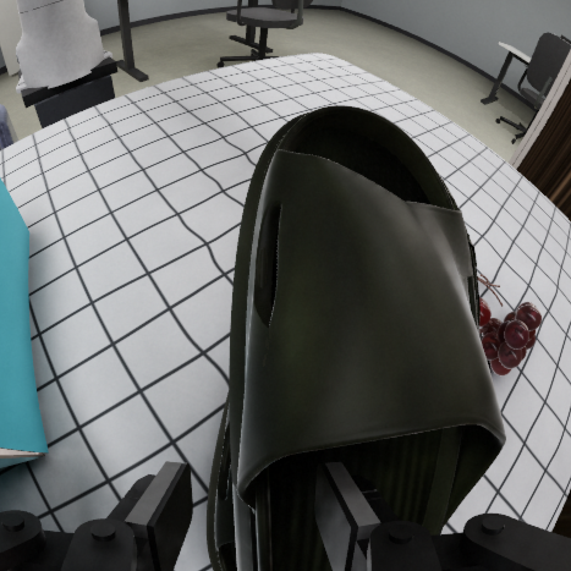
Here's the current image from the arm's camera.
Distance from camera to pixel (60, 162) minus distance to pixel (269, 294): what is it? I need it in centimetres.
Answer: 17.1 cm
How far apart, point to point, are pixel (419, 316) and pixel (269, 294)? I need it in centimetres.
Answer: 4.7 cm
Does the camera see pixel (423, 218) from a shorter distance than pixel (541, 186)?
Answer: yes
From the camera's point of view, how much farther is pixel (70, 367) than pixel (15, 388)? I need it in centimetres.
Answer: 4.3 cm
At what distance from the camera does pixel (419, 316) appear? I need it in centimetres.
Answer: 8.1 cm
